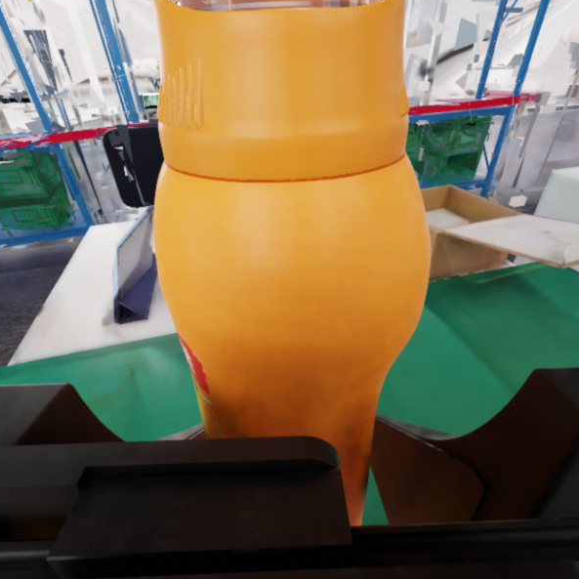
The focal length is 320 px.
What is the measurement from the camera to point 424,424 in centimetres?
40.6

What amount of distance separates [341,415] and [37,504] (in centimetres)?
5.6

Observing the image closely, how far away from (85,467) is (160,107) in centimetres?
6.1

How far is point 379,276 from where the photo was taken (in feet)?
0.203

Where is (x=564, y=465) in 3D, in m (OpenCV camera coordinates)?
(0.040, 0.026, 0.048)

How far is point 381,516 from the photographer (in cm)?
32.7

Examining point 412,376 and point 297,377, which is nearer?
point 297,377

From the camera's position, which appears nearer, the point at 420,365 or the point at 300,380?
the point at 300,380

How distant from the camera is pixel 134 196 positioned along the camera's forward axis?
1.590m

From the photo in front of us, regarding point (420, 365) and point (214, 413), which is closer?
point (214, 413)

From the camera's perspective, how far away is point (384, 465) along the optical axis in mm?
123

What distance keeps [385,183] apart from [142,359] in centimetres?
52.4

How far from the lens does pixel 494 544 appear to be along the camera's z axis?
0.120 ft

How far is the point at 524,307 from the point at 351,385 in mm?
660

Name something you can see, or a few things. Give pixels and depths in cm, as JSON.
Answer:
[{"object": "tablet stand", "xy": [134, 297], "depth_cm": 60.4}, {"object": "orange bottle", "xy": [276, 127], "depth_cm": 5.2}]

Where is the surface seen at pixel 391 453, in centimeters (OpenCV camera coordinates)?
(3.6, 5.8, 11.5)

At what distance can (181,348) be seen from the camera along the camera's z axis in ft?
1.718

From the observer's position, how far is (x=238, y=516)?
3.4 centimetres
